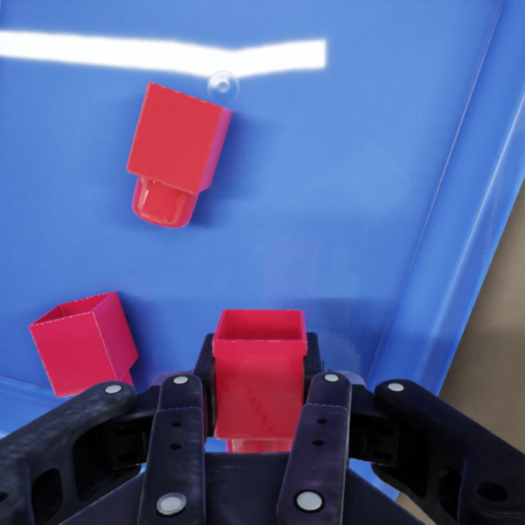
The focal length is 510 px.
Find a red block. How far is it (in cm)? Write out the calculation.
Location: (100, 346)
Edge pixels: (43, 363), (131, 333)
Size in the image = sqrt((131 - 43)^2 + (363 - 333)^2) = 93 px
True size: about 4.2 cm
Depth = focal length * true size / size in the image = 510 * 4.2 / 93 = 23.0 cm
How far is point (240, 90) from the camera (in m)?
0.234
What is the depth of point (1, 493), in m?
0.104
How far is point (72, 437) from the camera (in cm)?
12.5
